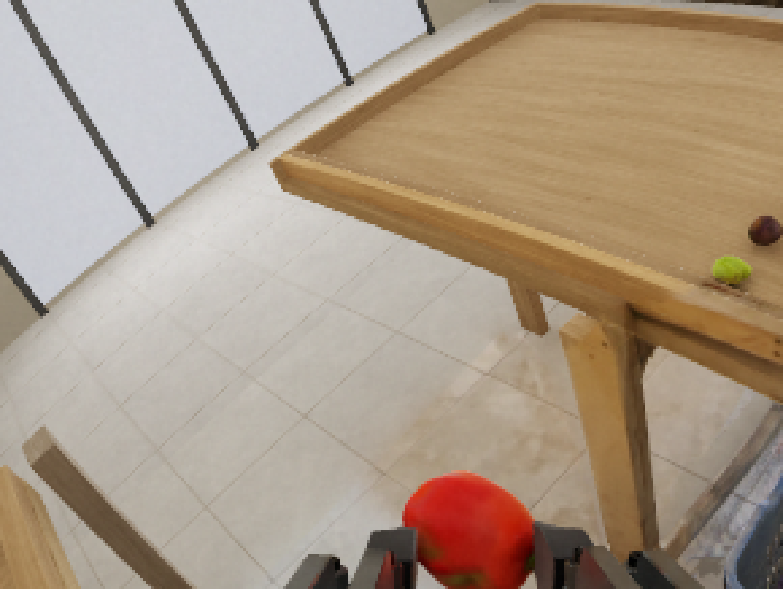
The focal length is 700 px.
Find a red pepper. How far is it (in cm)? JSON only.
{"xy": [498, 539], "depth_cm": 20.7}
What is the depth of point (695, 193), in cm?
98.0
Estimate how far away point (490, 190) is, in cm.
117.2
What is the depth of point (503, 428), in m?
1.96
